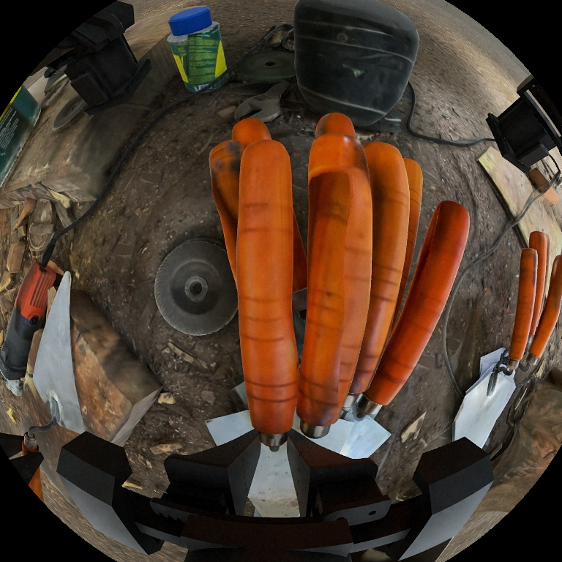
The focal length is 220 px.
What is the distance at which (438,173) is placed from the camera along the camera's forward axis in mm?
248

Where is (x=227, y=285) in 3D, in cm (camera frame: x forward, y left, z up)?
(21.1, 5.2, -0.5)

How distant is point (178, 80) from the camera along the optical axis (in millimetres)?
273

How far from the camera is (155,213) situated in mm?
231

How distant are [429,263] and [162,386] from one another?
11.14 inches

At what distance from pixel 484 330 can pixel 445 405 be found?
0.127 metres

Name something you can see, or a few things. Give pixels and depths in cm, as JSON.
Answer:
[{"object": "grey disc", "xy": [197, 311], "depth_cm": 21.3}, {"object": "brown rectangular block", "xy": [107, 402], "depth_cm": 14.8}, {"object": "orange handled steel trowel", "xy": [53, 379], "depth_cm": 14.7}]

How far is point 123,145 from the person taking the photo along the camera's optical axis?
246 mm

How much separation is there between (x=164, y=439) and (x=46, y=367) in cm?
17.7

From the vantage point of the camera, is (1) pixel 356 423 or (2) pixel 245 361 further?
(1) pixel 356 423

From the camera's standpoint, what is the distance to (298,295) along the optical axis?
15.7cm

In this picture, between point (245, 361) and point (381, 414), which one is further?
point (381, 414)

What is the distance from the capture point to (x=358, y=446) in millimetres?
177

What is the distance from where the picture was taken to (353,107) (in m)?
0.211

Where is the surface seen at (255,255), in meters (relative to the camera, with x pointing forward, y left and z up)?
(0.097, 0.011, 0.011)

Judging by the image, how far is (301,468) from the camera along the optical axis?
7.6cm

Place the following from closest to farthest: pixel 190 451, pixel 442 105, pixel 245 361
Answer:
pixel 245 361, pixel 190 451, pixel 442 105

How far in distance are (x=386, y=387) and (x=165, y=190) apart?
0.992 ft
